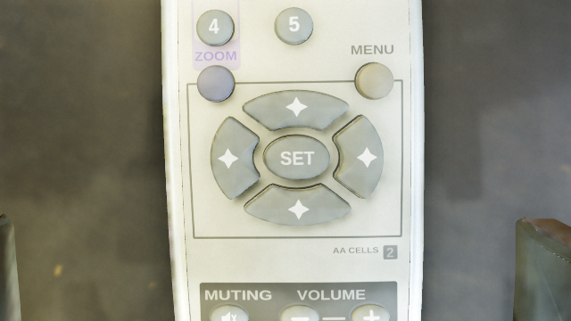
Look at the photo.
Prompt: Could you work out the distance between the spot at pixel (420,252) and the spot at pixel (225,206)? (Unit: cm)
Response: 3.6

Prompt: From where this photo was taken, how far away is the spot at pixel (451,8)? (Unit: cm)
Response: 13.7

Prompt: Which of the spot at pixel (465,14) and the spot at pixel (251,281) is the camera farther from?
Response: spot at pixel (465,14)

